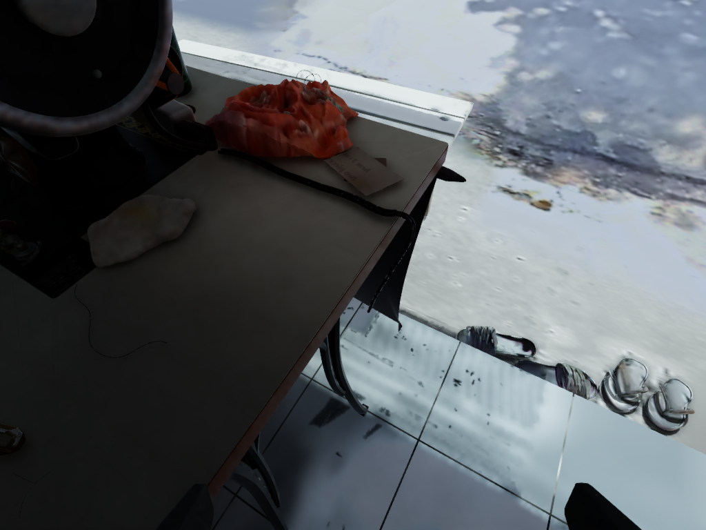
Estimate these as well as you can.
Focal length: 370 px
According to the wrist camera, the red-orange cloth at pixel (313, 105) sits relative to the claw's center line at 7.4 centimetres up.
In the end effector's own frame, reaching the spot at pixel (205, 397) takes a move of 8.8 centimetres to the left, 4.9 centimetres down and 8.0 centimetres forward.
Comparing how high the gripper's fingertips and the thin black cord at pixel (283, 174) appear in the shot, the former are lower.
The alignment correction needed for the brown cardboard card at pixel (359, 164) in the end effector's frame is 0.5 centimetres to the left and 3.1 centimetres up.
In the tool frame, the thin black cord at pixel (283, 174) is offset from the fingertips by 6.8 centimetres to the left, 2.6 centimetres up and 24.8 centimetres forward.
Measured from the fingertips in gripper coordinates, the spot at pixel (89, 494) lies 13.0 centimetres to the left, 6.6 centimetres down and 4.0 centimetres forward.
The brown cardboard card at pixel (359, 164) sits 26.5 centimetres from the gripper's fingertips.
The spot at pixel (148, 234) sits 23.7 centimetres from the gripper's fingertips.
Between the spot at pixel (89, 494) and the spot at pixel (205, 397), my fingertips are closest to the spot at pixel (205, 397).
